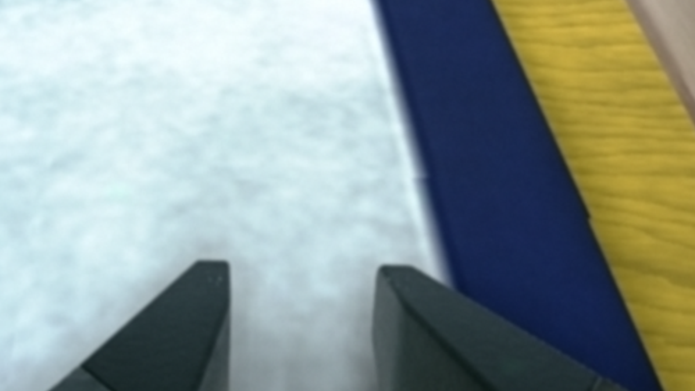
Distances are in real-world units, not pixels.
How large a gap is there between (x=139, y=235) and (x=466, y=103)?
60 millimetres

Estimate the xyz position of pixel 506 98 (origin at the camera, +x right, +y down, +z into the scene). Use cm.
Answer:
(2.6, -1.6, 15.7)

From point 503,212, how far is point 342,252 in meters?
0.025

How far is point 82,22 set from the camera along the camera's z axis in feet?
0.534

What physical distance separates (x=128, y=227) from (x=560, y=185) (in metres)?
0.065

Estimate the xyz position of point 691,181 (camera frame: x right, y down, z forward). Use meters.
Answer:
(0.056, -0.003, 0.160)

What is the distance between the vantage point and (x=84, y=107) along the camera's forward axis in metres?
0.146

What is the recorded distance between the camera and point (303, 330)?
0.392 ft

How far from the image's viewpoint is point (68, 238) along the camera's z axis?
12.6cm

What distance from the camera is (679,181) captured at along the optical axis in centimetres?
16.0

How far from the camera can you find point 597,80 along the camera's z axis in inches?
7.02

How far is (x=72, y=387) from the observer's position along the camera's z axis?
7.1 centimetres

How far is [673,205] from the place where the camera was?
0.156 metres

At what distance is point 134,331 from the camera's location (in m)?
0.083

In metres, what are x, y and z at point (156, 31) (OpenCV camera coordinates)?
(-0.035, -0.030, 0.163)

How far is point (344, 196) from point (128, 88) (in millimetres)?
43

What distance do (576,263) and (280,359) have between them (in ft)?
0.145

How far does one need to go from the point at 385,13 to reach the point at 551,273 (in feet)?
0.212
